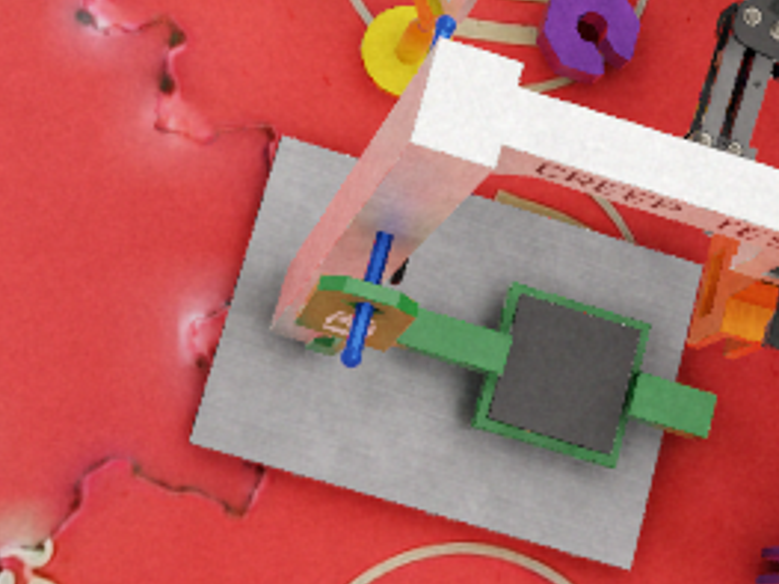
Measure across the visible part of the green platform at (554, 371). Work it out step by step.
Real size ≈ 6.0 cm
Endpoints: (533, 444), (576, 302)
Apparent size = √((576 − 533)² + (444 − 302)²) = 148 px
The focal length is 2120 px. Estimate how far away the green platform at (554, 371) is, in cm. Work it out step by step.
Distance from the camera = focal length × real size ÷ apparent size = 2120 × 6.0 ÷ 148 = 85.9 cm
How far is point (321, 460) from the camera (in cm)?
84.2
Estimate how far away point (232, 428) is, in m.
0.838
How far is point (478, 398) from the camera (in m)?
0.847
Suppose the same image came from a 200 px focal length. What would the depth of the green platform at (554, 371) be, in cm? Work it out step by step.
Distance from the camera = focal length × real size ÷ apparent size = 200 × 6.0 ÷ 148 = 8.1 cm
